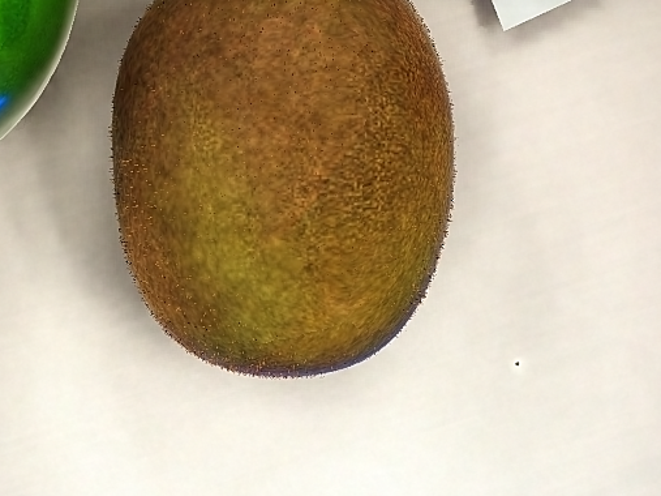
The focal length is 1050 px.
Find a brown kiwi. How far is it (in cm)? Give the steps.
Position in the image: (273, 259)
Edge pixels: (113, 189), (453, 189)
Size in pixels = 453 - 113 = 340 px
True size ≈ 5.5 cm
Distance from the camera = focal length · true size / size in pixels = 1050 · 5.5 / 340 = 17.0 cm
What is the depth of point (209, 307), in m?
0.167
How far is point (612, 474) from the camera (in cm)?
22.4
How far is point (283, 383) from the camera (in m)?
0.217
